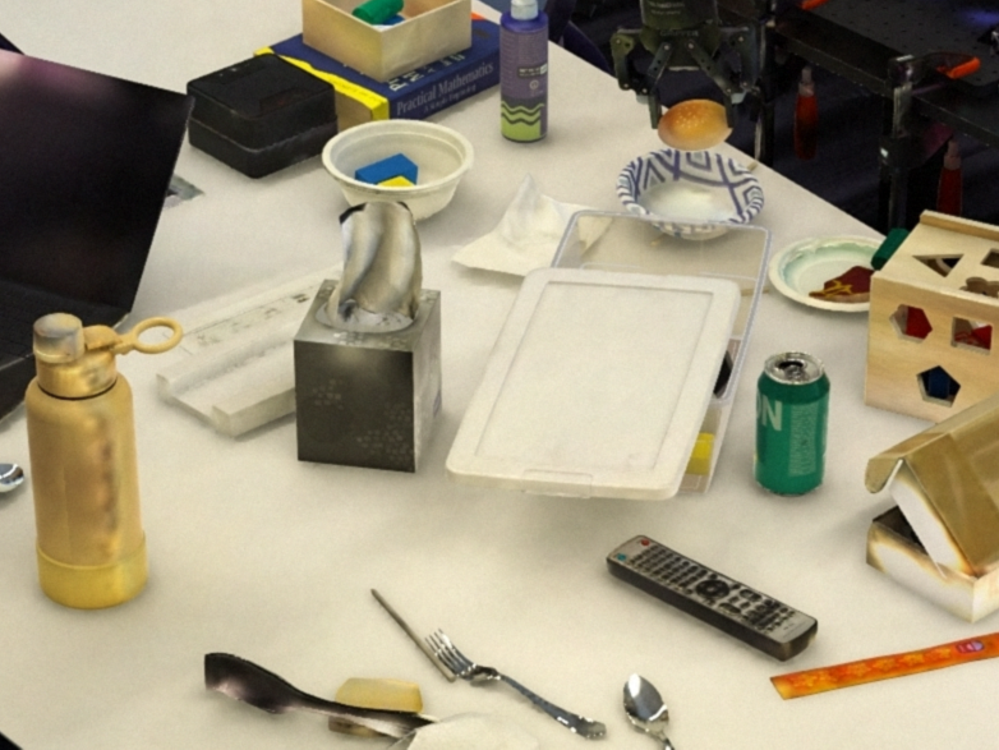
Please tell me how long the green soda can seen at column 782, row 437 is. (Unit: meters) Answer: It comes to about 0.13m.
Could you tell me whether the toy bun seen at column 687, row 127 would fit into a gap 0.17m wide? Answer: yes
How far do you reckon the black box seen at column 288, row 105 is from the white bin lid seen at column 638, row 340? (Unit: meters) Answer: Around 0.66m.
